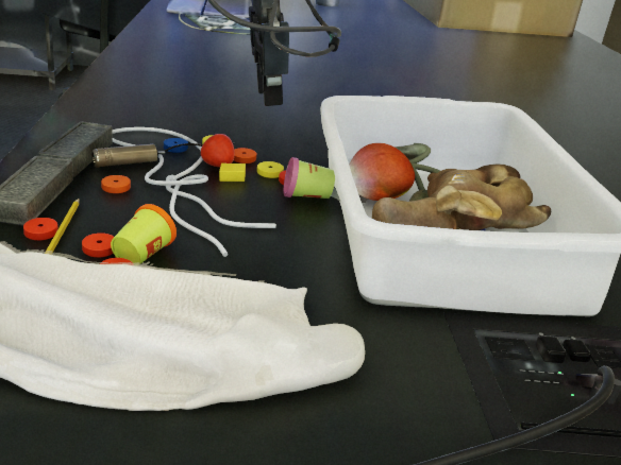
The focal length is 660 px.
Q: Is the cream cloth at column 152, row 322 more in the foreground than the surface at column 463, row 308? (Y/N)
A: Y
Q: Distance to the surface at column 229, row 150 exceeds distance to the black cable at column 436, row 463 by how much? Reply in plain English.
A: In this image, the surface at column 229, row 150 is behind the black cable at column 436, row 463 by roughly 42.5 centimeters.
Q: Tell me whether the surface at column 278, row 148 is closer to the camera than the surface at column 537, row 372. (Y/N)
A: N
